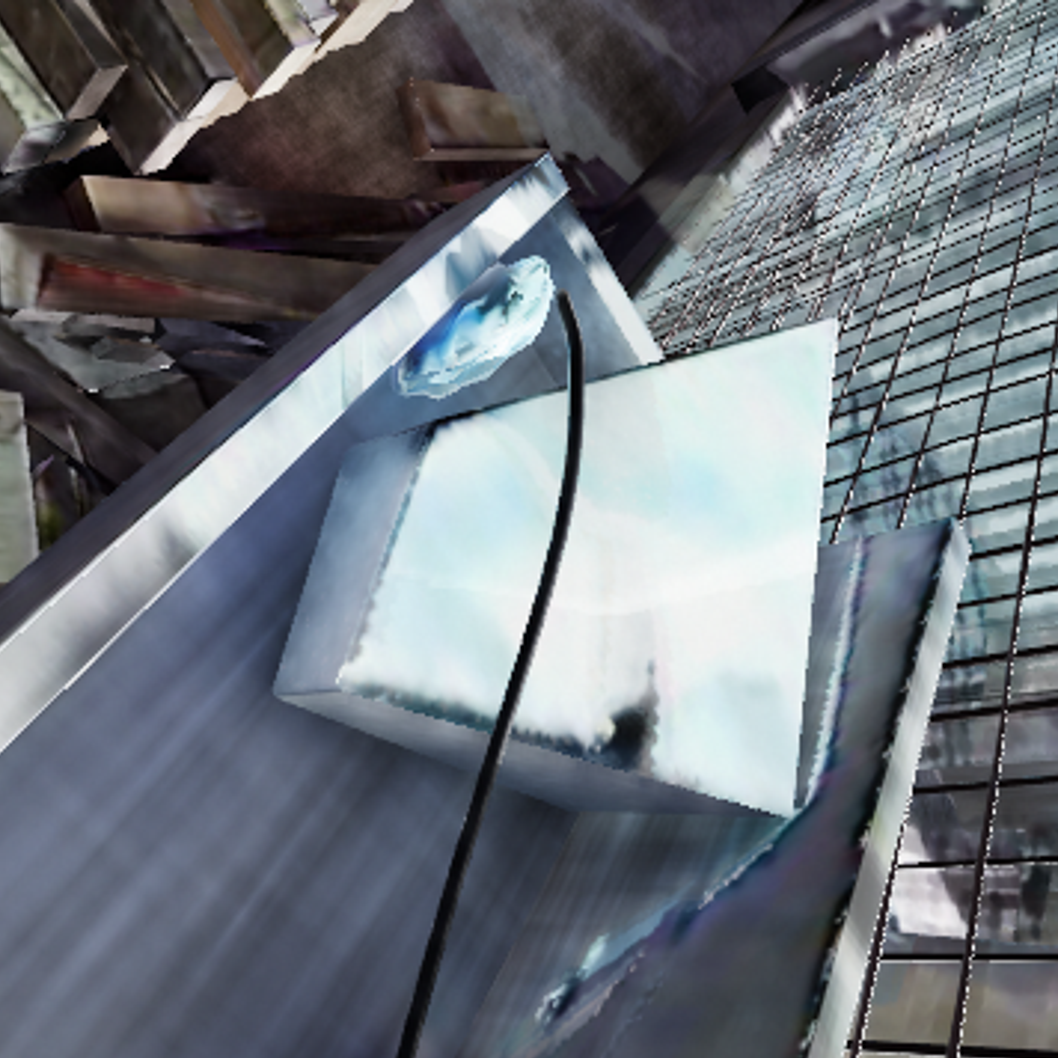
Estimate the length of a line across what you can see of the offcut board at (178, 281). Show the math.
True span ≈ 5.1 cm
Opposite edges: (176, 317), (181, 244)
Apparent span = √((181 - 176)² + (317 - 244)²) = 73 px
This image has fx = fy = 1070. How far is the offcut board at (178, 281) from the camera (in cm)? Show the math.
Distance from the camera = focal length × true span / apparent span = 1070 × 5.1 / 73 = 74.8 cm
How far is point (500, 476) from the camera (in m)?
0.264
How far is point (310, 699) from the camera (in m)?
0.252
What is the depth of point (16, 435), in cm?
60.5
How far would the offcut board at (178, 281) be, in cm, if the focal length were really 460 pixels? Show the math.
Distance from the camera = focal length × true span / apparent span = 460 × 5.1 / 73 = 32.1 cm
